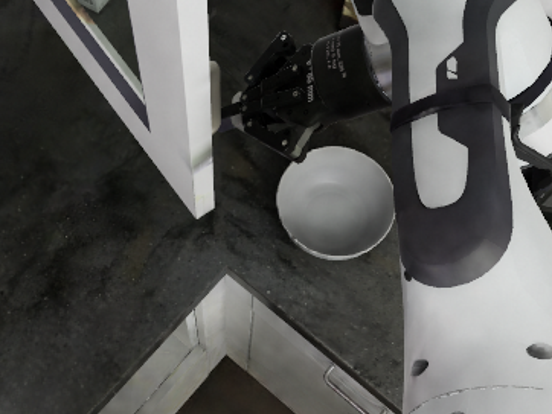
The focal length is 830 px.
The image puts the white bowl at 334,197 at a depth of 124.5 cm.
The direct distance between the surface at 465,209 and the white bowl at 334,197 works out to 84.8 cm.
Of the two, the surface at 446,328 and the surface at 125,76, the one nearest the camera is the surface at 446,328.
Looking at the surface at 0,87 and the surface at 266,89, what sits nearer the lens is the surface at 266,89.
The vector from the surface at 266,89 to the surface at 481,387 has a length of 40.9 cm.
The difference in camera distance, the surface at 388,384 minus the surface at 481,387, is 77.6 cm.
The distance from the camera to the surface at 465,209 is 39.7 cm.
